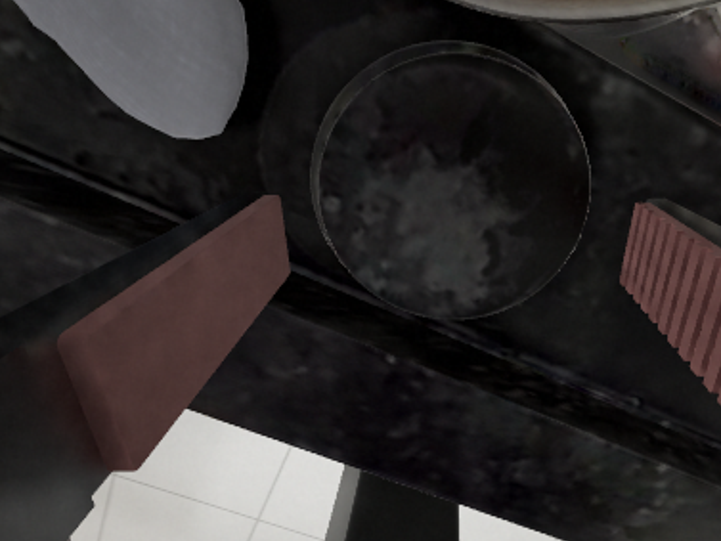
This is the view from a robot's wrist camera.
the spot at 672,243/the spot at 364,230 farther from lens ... spot at 364,230
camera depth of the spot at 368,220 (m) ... 0.11
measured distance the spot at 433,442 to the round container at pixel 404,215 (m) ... 0.08
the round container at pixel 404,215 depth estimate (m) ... 0.11
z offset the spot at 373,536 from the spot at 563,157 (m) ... 0.39
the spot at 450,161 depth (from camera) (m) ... 0.10
